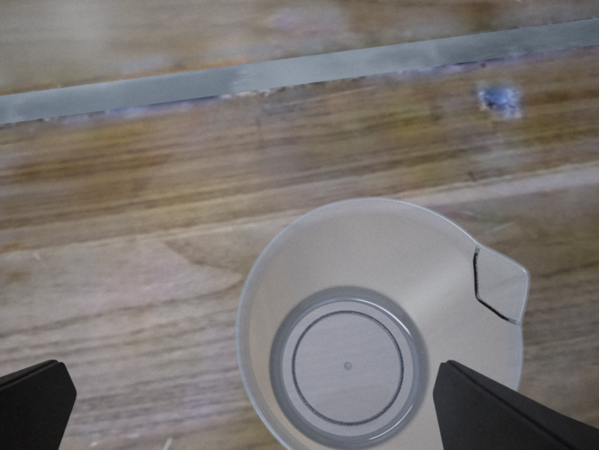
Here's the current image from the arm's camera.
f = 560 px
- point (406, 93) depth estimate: 0.285 m
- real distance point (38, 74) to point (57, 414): 0.229 m
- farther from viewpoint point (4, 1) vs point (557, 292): point (4, 1)
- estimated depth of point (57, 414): 0.108 m
